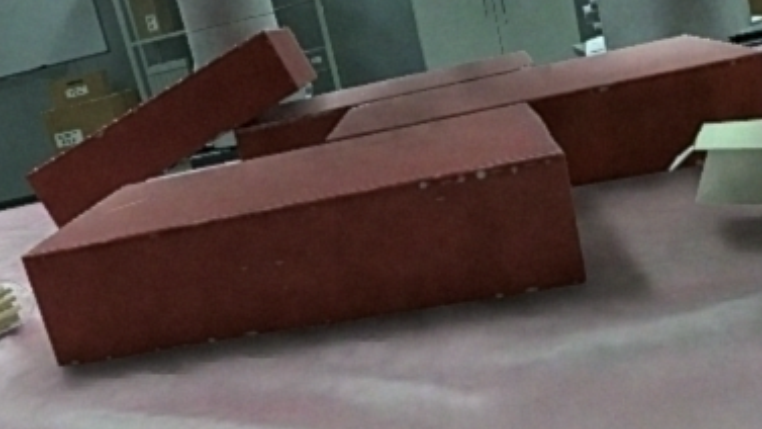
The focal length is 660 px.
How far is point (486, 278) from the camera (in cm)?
26.0
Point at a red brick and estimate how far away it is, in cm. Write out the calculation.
Location: (290, 211)
Edge pixels: (30, 285), (571, 189)
Size in the image = √((571 - 30)² + (285 - 189)²) = 549 px
True size ≈ 22.9 cm
Depth = focal length × true size / size in the image = 660 × 22.9 / 549 = 27.5 cm
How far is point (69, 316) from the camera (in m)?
0.288
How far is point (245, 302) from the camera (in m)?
0.277
